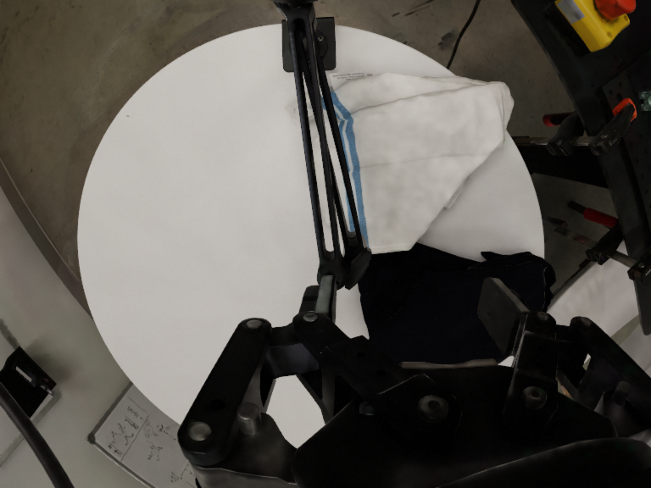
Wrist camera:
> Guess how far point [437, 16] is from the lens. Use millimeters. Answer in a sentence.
Along the camera's viewing axis, point [437, 16] is 981 millimeters out.
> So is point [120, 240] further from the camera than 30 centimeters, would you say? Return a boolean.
True
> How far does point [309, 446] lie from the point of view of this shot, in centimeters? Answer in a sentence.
The range from the camera to point [309, 446] is 6.4 centimeters.
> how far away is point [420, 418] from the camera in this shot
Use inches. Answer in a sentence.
The z-distance from the camera to point [420, 418] is 2.4 inches.
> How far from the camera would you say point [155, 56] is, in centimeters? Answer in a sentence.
The camera is separated from point [155, 56] by 106.6 centimeters.
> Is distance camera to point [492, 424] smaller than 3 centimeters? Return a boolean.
False
